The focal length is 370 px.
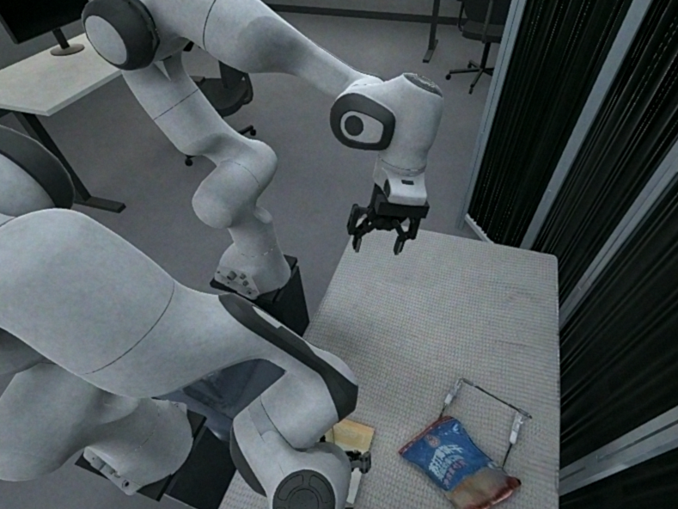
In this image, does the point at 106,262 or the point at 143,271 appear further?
the point at 143,271

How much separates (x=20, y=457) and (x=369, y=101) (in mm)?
657

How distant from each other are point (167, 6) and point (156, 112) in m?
0.204

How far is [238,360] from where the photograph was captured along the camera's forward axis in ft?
1.241

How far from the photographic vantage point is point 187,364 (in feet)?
1.110

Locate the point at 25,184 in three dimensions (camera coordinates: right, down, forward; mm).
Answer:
(-262, -58, 323)

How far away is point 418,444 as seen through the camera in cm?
75.7

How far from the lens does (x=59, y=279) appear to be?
10.51 inches

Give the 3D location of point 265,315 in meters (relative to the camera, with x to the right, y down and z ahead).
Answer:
(-0.083, 0.069, 0.419)

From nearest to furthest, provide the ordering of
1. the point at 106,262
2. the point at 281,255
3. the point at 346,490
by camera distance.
the point at 106,262, the point at 346,490, the point at 281,255

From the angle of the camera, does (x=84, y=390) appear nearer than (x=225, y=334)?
No

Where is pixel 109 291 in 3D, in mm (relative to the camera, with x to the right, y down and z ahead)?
(-173, 29, 287)

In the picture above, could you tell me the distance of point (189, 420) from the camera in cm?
82.4

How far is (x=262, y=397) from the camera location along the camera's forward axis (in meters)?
0.487

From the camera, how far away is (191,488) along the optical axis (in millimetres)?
825

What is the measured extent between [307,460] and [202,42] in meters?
0.615

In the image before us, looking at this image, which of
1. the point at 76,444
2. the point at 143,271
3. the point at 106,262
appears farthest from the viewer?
the point at 76,444

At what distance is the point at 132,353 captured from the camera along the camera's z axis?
304mm

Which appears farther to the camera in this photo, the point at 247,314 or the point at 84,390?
the point at 84,390

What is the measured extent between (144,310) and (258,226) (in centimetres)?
60.3

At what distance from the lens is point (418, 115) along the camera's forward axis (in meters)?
0.572

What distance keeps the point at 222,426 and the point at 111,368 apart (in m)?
0.915

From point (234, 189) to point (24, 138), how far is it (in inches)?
17.94
